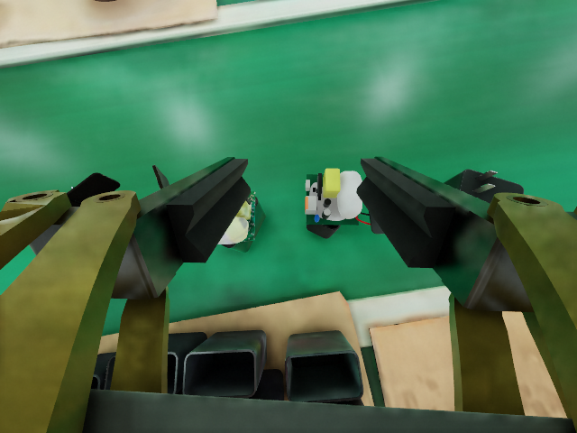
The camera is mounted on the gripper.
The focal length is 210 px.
1. what depth is the black housing @ (228, 369) at
(Unit: millimeters) Format: JSON
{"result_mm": 188}
2. The spot at (149, 244) vs the circuit board @ (342, 209), which is nearer the lens? Format: JSON
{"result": "spot at (149, 244)"}
3. From the camera, how far is the spot at (551, 316) (millimeters)? Format: JSON
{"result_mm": 21}
4. Could you tell me how far apart the circuit board @ (342, 209) and the black housing @ (228, 369) really are (millimeters)? Format: JSON
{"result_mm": 174}
5. how far is the spot at (551, 316) from the spot at (433, 398) in real life
(Unit: millimeters) Format: JSON
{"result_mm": 245}
